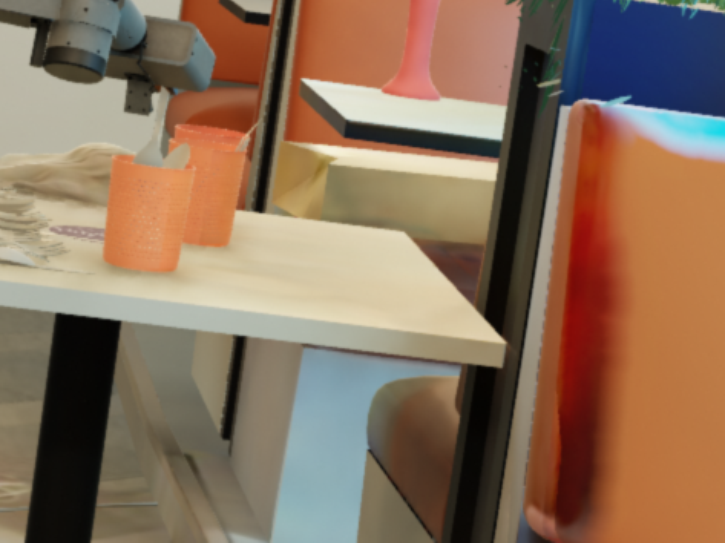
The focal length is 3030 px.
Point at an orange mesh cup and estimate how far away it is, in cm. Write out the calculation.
Pixel: (155, 259)
Edges: (136, 269), (153, 167)
Apparent span = √((153 - 136)² + (269 - 167)²) = 103 px
True span ≈ 10.9 cm
Depth = focal length · true span / apparent span = 3030 · 10.9 / 103 = 320.7 cm
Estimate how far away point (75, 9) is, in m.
2.870
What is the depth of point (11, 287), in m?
2.962
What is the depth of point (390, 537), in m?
3.709
